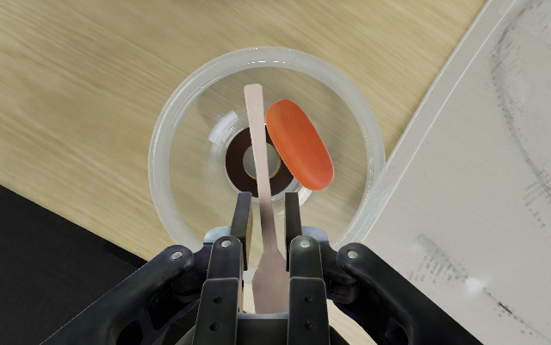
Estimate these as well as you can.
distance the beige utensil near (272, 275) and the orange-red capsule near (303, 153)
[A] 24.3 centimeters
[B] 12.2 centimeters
B
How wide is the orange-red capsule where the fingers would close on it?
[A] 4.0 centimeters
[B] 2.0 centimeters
A
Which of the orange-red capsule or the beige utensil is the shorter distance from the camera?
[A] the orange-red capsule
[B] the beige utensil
B
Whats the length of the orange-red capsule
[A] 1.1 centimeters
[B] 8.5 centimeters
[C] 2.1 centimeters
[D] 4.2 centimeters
B
